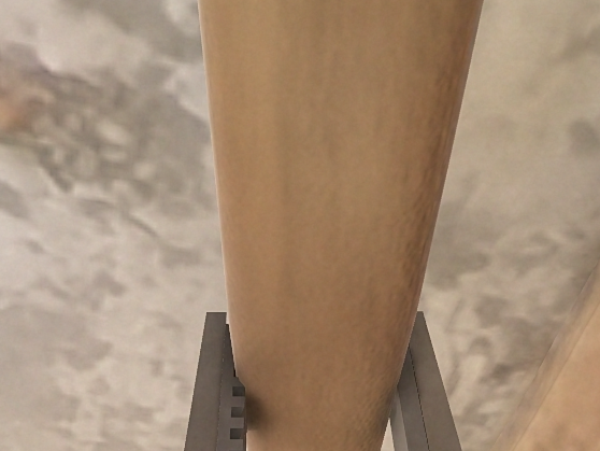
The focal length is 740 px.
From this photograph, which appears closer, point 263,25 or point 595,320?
point 263,25

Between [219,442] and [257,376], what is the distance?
1.1 cm

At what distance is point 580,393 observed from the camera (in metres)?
0.197

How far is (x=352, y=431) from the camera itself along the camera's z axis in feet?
0.395

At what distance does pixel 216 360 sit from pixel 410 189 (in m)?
0.050

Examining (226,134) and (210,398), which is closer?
(226,134)

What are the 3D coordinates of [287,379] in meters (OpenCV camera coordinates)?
(-0.002, 0.023, 0.112)

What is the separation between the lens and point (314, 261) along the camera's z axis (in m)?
0.096

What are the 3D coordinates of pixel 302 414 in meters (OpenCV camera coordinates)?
(0.000, 0.030, 0.117)

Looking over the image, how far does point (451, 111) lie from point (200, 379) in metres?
0.060

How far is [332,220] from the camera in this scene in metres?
0.092

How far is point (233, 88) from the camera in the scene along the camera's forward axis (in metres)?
0.084

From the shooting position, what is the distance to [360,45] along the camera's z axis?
7.7 cm

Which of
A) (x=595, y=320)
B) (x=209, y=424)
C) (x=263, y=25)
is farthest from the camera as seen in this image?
(x=595, y=320)

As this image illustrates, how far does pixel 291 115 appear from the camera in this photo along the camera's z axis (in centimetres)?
8.3

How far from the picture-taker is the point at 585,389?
19.5 cm

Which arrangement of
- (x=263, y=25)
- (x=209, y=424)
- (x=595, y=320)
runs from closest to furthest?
1. (x=263, y=25)
2. (x=209, y=424)
3. (x=595, y=320)

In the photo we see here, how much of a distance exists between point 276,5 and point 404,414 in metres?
0.068

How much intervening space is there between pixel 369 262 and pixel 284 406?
0.106 feet

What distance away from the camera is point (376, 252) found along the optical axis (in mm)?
96

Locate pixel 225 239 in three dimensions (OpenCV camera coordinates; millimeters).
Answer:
(-10, 2, 102)
